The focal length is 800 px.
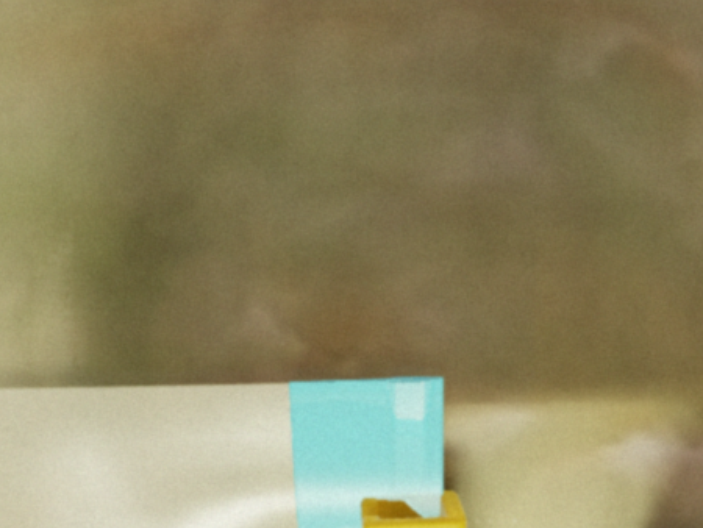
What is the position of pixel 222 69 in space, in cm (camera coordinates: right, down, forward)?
(-1.2, -1.9, 7.5)

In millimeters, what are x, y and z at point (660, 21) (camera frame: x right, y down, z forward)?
(29, -25, 72)

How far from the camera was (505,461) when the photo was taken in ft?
0.261

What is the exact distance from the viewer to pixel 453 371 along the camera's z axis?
78 millimetres

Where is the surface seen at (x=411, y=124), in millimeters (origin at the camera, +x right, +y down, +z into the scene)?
(6, -13, 75)

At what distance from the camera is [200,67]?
75mm

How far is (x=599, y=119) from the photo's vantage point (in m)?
0.074

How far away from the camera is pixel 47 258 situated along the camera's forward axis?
3.08 inches

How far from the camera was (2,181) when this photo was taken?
77mm

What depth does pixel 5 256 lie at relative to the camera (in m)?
0.078

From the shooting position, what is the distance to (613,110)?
0.243 ft

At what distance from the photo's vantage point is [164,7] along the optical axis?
0.074 metres

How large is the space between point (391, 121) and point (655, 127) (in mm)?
26
